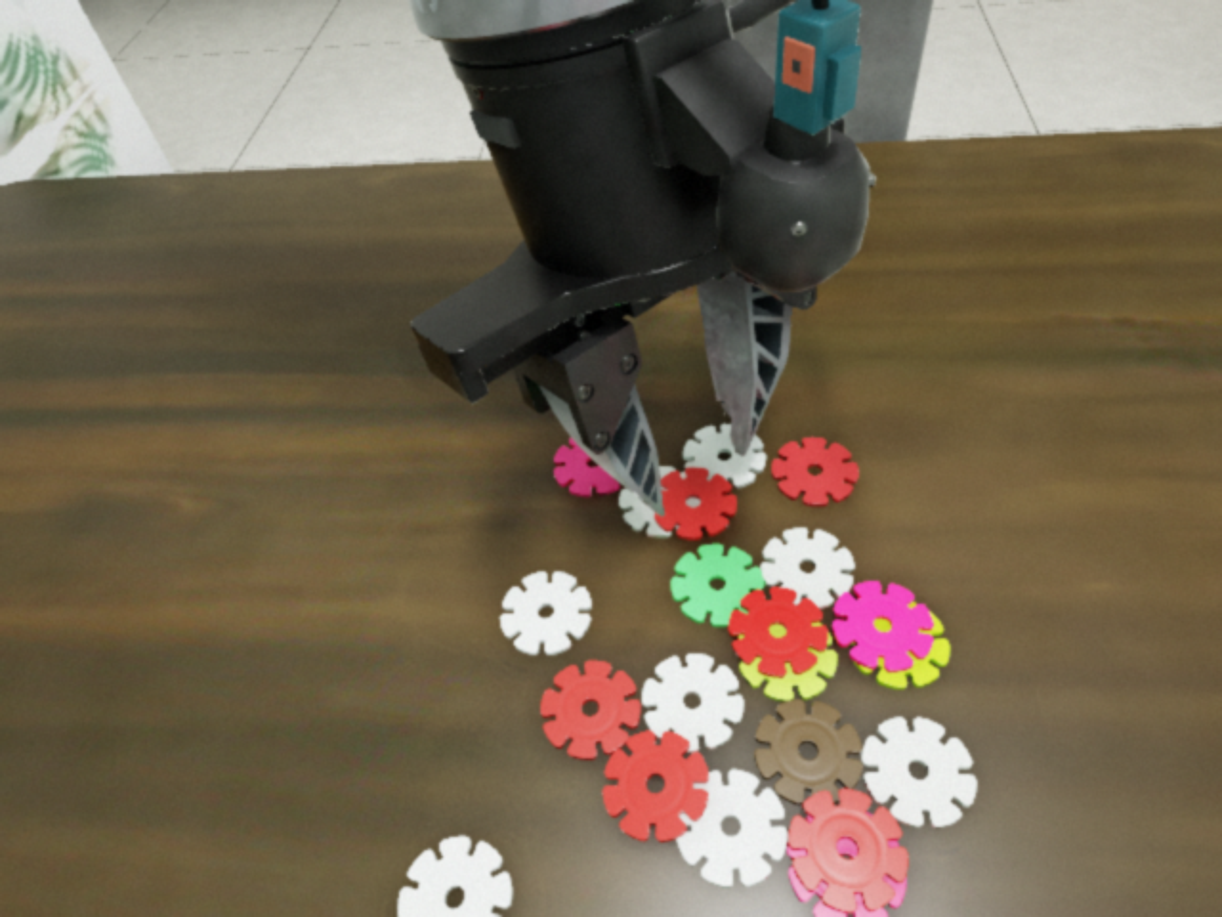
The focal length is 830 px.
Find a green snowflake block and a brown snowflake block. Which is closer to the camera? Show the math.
Green snowflake block: at (697, 575), depth: about 29.1 cm
Brown snowflake block: at (785, 747), depth: about 25.0 cm
Depths: 25.0 < 29.1
Closer to the camera: brown snowflake block
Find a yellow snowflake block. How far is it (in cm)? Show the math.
Pixel: (921, 675)
Opposite edges: (876, 680), (948, 657)
Span in pixels = sqrt((948 - 876)^2 + (680 - 657)^2) = 76 px
True span: about 2.5 cm
Depth = focal length * true span / span in pixels = 830 * 2.5 / 76 = 27.3 cm
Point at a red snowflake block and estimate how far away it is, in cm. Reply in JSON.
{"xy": [694, 520], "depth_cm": 30.3}
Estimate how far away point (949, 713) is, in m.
0.255
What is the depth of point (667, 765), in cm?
24.8
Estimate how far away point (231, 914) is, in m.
0.238
